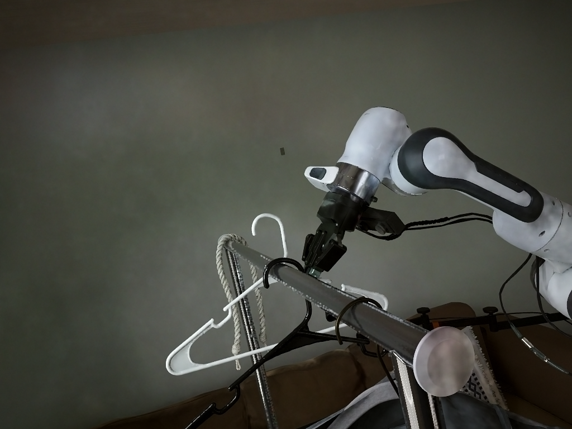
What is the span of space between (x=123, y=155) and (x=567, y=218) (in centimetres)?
183.5

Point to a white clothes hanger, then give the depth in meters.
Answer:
(180, 366), 0.716 meters

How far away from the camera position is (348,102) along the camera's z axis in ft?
7.989

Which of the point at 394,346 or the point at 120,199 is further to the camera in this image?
the point at 120,199

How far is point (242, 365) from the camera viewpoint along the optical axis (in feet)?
7.427

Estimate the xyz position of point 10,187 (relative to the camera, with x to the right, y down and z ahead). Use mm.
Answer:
(-1212, -117, 1914)

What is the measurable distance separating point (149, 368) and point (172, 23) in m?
1.680

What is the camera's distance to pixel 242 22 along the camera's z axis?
2233mm

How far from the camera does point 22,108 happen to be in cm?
192.3

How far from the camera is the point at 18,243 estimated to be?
1927 mm

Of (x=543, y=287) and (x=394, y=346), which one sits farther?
(x=543, y=287)

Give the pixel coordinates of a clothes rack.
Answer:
(414, 360)

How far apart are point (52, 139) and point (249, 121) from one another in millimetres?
924

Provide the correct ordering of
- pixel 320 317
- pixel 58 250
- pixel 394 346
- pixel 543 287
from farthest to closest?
pixel 320 317 → pixel 58 250 → pixel 543 287 → pixel 394 346

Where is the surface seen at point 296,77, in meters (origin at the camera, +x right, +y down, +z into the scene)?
(0.058, -0.735, 2.335)

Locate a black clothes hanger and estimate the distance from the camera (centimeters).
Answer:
(300, 332), 56.4 centimeters

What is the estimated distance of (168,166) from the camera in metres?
2.129

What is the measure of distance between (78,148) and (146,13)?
71.4 centimetres

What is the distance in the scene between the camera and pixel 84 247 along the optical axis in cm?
201.3

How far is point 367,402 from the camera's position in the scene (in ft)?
1.236

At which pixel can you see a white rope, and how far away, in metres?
(220, 243), 0.913 metres
